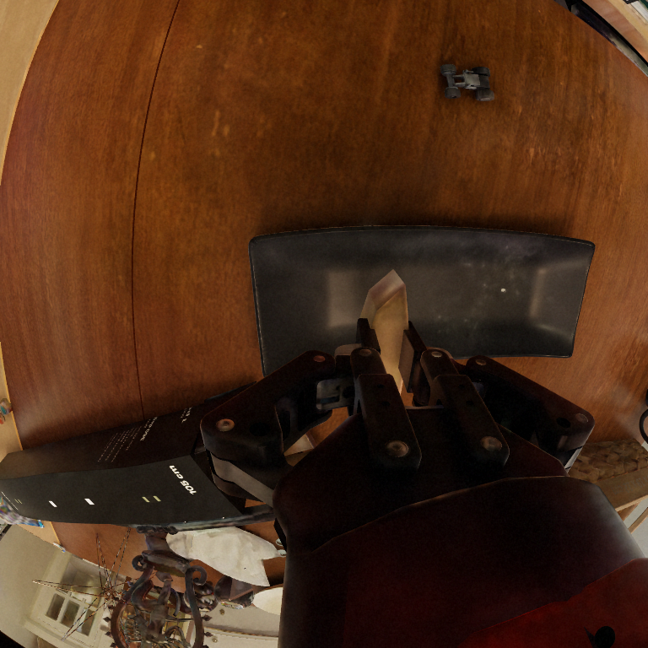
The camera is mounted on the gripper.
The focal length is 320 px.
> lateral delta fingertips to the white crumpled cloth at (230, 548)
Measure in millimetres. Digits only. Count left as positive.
149
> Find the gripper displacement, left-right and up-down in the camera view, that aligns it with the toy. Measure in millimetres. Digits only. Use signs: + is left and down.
[-75, -165]
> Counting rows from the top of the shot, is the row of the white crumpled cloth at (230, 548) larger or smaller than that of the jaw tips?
Larger.
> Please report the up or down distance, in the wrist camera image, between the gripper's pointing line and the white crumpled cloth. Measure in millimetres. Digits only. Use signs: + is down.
314
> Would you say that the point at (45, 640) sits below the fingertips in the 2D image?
Yes.
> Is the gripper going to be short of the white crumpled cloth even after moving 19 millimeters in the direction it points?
Yes.
